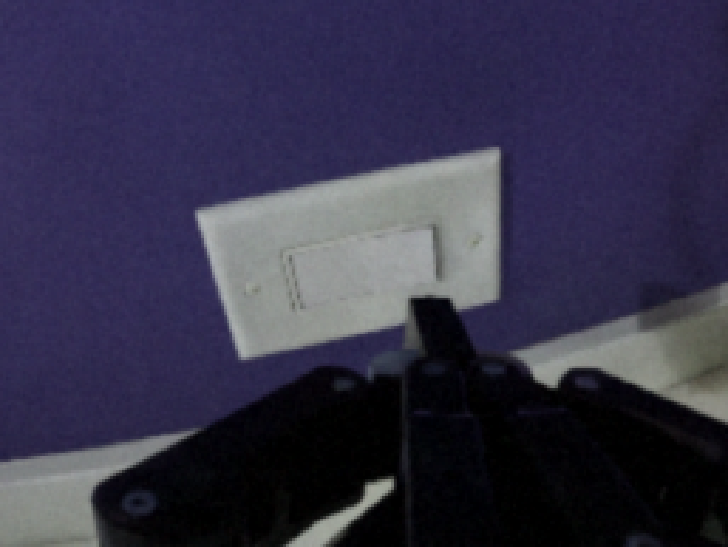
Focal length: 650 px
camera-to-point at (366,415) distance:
12.1 centimetres
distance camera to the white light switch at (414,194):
25.7 centimetres
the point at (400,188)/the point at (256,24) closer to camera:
the point at (256,24)
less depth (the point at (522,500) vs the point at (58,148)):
the point at (522,500)
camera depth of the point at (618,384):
12.4 centimetres
